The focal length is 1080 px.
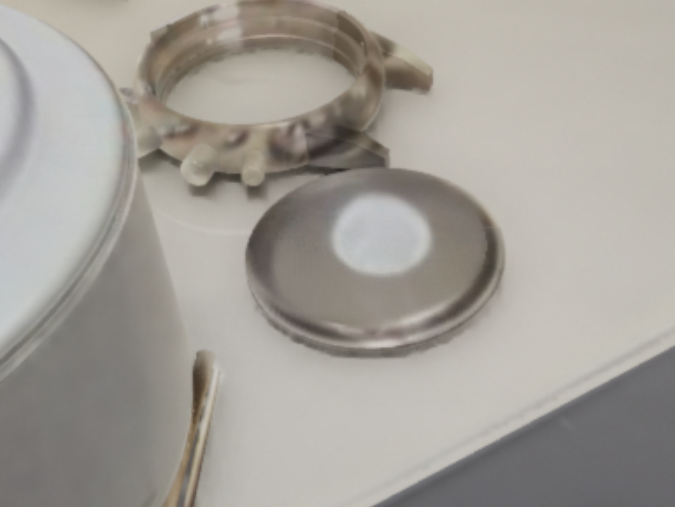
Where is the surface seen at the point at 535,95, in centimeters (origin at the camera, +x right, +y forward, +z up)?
(3.2, 17.6, 2.6)

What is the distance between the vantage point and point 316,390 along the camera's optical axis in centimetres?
13.4

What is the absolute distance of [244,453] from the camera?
0.128m

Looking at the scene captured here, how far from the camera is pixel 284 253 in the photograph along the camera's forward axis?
148 millimetres

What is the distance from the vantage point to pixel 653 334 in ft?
0.449

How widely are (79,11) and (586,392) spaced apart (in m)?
0.124

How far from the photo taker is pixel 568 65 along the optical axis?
0.181 metres

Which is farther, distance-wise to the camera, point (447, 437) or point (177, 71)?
point (177, 71)

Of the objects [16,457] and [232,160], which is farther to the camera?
[232,160]

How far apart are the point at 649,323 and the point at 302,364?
0.045 meters

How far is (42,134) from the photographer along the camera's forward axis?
0.334 feet

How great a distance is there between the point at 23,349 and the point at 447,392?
61 millimetres

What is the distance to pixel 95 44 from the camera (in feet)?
0.640

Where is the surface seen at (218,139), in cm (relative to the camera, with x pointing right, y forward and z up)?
(-1.8, 15.9, 1.7)

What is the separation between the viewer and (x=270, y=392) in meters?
0.134

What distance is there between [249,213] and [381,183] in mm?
20

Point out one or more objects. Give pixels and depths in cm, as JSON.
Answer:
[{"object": "empty watch case", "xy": [162, 65], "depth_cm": 17.8}]
